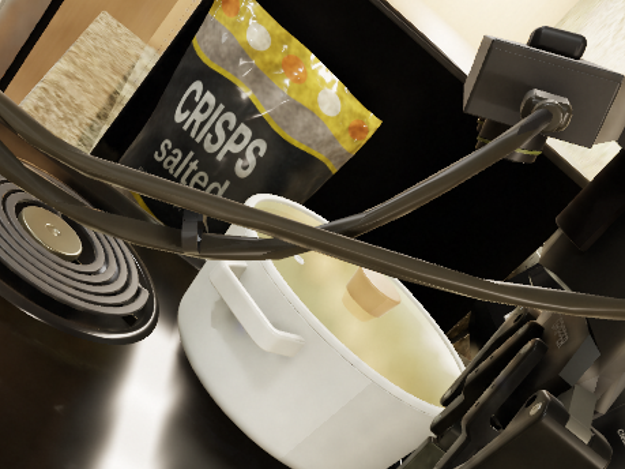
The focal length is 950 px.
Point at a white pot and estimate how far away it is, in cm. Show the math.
Location: (305, 431)
Edges: (187, 290), (387, 467)
Apparent span = √((387 - 187)² + (467 - 290)²) = 267 px
Physical span ≈ 21.1 cm
Depth = focal length · physical span / apparent span = 950 · 21.1 / 267 = 75.1 cm
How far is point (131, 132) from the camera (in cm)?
104.4
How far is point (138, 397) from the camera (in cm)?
69.5
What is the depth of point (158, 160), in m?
0.956
